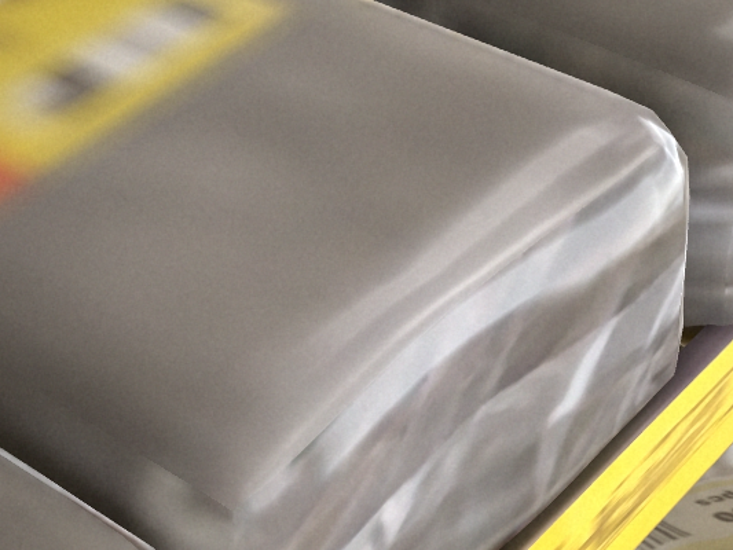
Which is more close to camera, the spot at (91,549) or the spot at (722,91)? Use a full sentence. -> Of the two, the spot at (91,549) and the spot at (722,91), the one nearest the camera is the spot at (91,549).
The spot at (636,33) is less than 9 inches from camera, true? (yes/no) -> no
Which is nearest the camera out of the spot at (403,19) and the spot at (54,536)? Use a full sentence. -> Looking at the spot at (403,19) and the spot at (54,536), the camera sits closer to the spot at (54,536).
